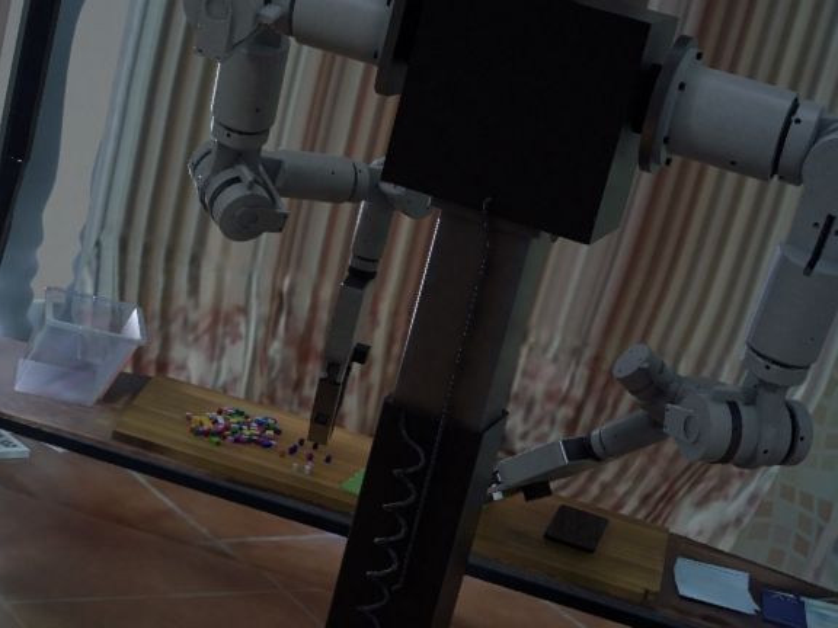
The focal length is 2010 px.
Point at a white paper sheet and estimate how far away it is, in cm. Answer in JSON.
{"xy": [723, 586], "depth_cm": 313.4}
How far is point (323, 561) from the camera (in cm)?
409.2
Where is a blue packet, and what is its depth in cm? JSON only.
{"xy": [776, 604], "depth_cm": 312.3}
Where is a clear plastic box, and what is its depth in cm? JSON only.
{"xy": [72, 351], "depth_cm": 323.0}
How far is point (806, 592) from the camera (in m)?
3.224
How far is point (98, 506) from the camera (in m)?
4.098
